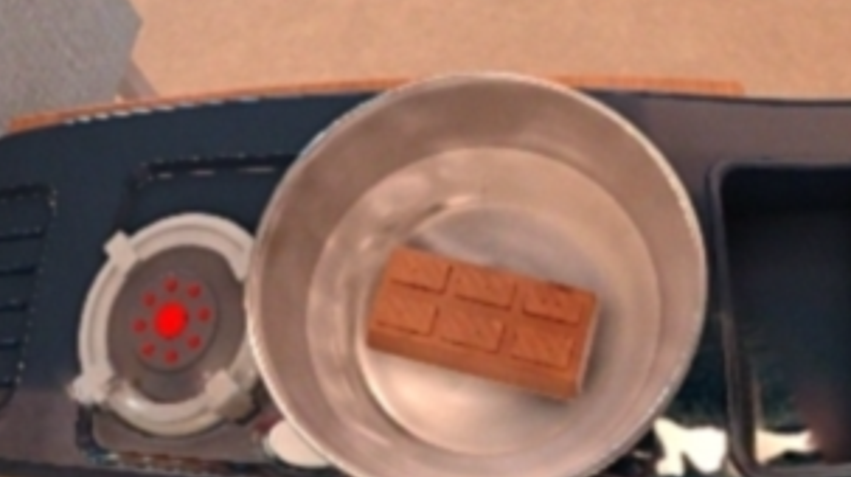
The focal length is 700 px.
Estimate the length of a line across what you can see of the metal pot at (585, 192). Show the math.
Physical span ≈ 11.8 cm
Edge pixels: (247, 290), (707, 290)
Span in pixels = 707 - 247 = 460 px
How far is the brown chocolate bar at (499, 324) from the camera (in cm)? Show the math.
Physical span ≈ 6.5 cm
Edge pixels: (376, 294), (589, 347)
Span in pixels = √((589 - 376)² + (347 - 294)²) = 219 px
Distance from the camera = focal length × physical span / span in pixels = 700 × 6.5 / 219 = 20.8 cm
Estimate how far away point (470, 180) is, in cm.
22.7
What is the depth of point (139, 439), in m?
0.215
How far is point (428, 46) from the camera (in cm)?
119.0
